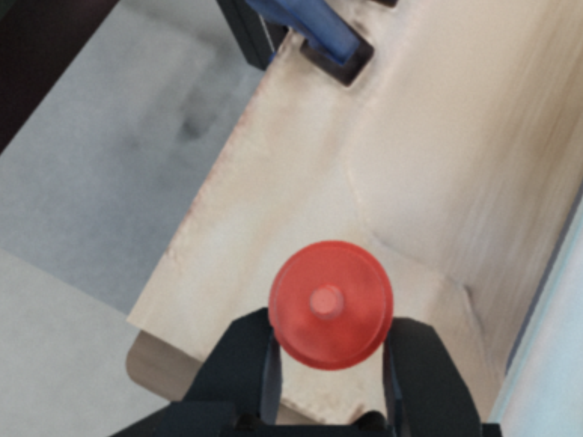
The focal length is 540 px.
Which is closer to the camera if you compare the spot at pixel [234, 434] and the spot at pixel [368, 290]?
A) the spot at pixel [234, 434]
B) the spot at pixel [368, 290]
Answer: A
Distance, the spot at pixel [570, 320] to the spot at pixel [234, 434]?
A) 5.3 inches
B) 12.9 inches
C) 3.4 inches
D) 8.3 inches
Answer: A
Is the spot at pixel [558, 287] nearer the camera than the spot at pixel [363, 433], or is it the reverse?
A) the spot at pixel [558, 287]
B) the spot at pixel [363, 433]
Answer: B
